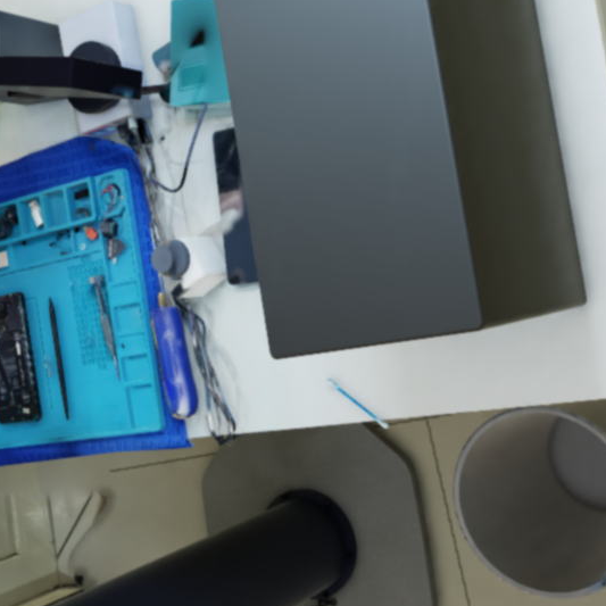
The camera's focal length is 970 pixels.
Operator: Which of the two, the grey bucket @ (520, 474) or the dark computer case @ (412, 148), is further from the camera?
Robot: The grey bucket, by depth.
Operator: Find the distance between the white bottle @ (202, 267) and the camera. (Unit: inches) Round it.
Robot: Somewhere near 39 inches.
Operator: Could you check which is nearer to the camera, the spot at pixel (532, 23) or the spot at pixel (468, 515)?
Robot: The spot at pixel (532, 23), it seems.
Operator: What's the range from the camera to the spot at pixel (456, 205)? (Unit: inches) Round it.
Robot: It's about 25 inches away.
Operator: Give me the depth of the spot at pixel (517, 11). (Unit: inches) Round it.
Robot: I'd say 31 inches.
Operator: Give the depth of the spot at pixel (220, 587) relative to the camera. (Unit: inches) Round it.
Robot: Depth: 60 inches.
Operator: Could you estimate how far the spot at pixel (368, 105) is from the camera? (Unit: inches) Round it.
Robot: 26 inches, roughly.
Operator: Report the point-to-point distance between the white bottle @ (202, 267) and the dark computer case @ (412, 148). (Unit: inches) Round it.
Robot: It comes to 16 inches.
